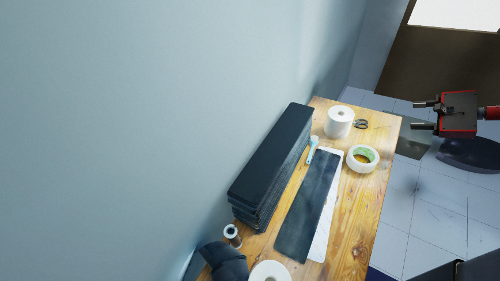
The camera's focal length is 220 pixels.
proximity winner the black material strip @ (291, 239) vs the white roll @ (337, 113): The black material strip.
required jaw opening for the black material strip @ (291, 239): 101 millimeters.
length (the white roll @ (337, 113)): 143 millimeters.
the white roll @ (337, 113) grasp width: 102 millimeters.
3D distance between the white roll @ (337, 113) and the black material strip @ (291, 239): 520 millimeters.
